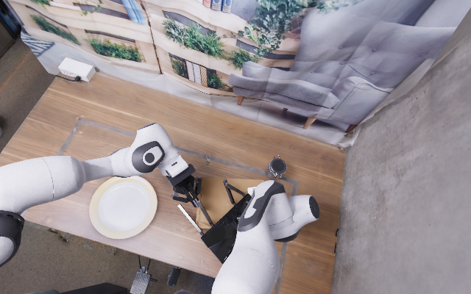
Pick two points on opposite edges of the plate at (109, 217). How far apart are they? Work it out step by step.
Physical size ≈ 26.3 cm
Opposite edges: (89, 208), (156, 206)
Size in pixels = √((156 − 89)² + (208 − 206)²) = 67 px
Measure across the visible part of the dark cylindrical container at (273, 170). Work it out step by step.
Physical size ≈ 7.8 cm
Opposite edges: (269, 162), (283, 174)
Size in pixels = √((283 − 269)² + (174 − 162)²) = 18 px
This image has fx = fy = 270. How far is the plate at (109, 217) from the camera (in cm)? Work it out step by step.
Distance = focal length × physical size ÷ size in pixels = 270 × 26.3 ÷ 67 = 106.0 cm
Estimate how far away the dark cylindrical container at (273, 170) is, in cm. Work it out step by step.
Distance = focal length × physical size ÷ size in pixels = 270 × 7.8 ÷ 18 = 117.0 cm
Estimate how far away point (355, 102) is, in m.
1.05
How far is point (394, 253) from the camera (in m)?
0.82
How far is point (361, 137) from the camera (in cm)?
126.4
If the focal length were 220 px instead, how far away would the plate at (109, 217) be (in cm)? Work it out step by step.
Distance = focal length × physical size ÷ size in pixels = 220 × 26.3 ÷ 67 = 86.4 cm
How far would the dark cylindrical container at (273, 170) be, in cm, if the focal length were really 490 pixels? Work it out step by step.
Distance = focal length × physical size ÷ size in pixels = 490 × 7.8 ÷ 18 = 212.3 cm
